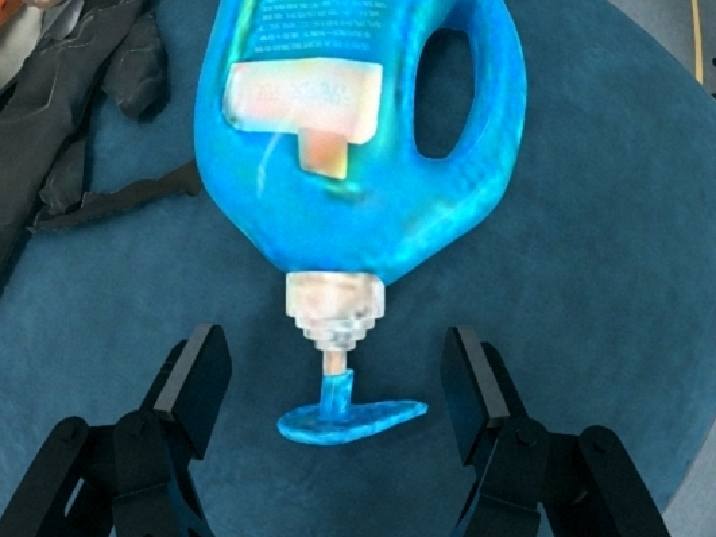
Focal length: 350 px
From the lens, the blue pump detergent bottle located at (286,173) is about 4 in away.
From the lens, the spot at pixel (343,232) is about 4 in away.
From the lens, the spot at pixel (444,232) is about 5 in away.
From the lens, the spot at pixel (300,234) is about 4 in away.
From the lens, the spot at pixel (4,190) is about 5 in away.
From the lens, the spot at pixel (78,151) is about 6 in away.
